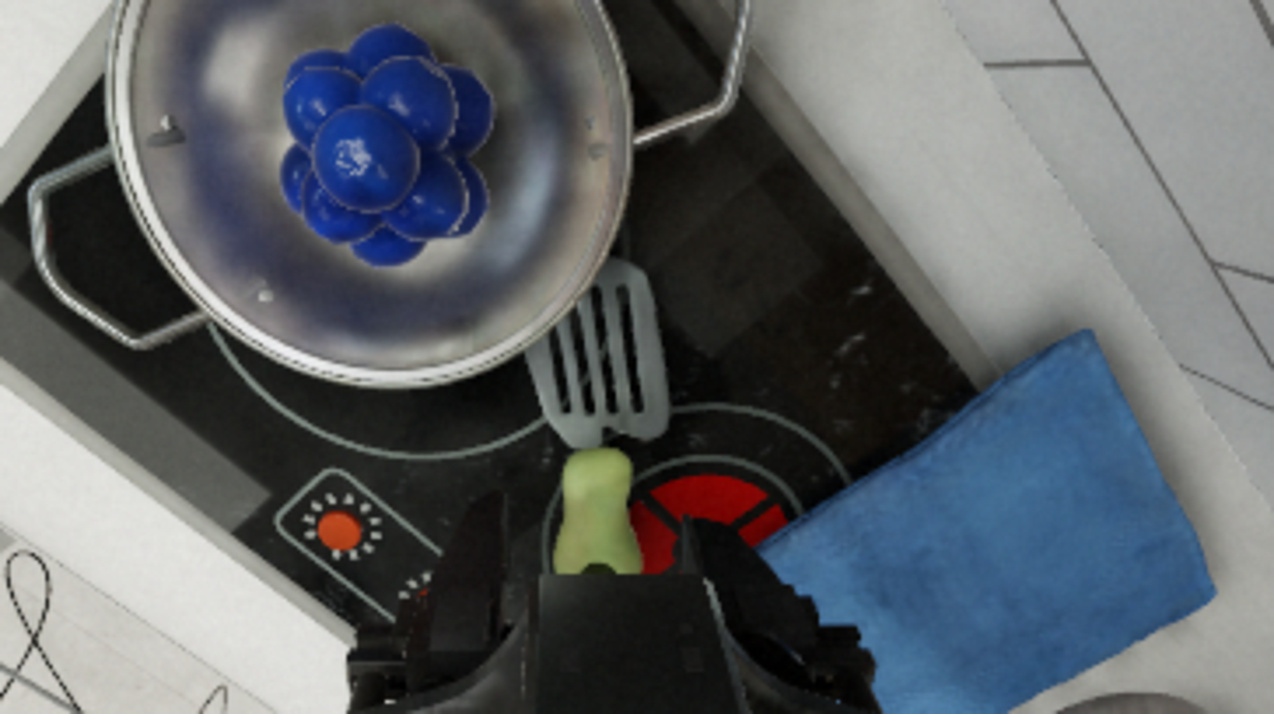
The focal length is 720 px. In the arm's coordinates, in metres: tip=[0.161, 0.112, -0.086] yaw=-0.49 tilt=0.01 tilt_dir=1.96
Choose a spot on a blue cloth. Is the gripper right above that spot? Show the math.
Blue cloth: at (1048, 537)
Going straight down, the gripper lands at: (597, 519)
Offset right in the image ≈ 0.122 m
Offset up in the image ≈ -0.010 m
Image right, in the arm's axes = (cos(yaw), sin(yaw)) = (cos(-0.49), sin(-0.49)) = (0.882, -0.471)
Image up, in the arm's axes = (-sin(yaw), cos(yaw)) = (0.471, 0.882)
Move = offset right × image right + offset up × image up = 0.122 × (0.882, -0.471) + (-0.010) × (0.471, 0.882) = (0.103, -0.066) m
Target = tip + move = (0.161, 0.112) + (0.103, -0.066) = (0.264, 0.046) m
Distance to move = √(0.103² + (-0.066)²) = 0.122 m
Lined up (within 0.02 m)? 0.122 ≥ 0.02, so no
